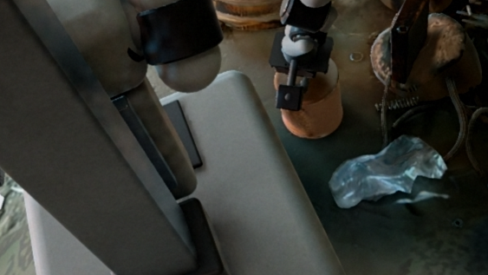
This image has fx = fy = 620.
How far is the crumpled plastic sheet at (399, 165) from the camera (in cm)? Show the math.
True size ≈ 19.8 cm
Opposite edges: (333, 195), (435, 150)
Size in the image = √((435 - 333)² + (195 - 150)²) = 111 px
Distance = focal length × true size / size in the image = 620 × 19.8 / 111 = 110.6 cm
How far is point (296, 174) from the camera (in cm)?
101.5
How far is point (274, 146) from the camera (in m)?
1.035
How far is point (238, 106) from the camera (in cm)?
108.8
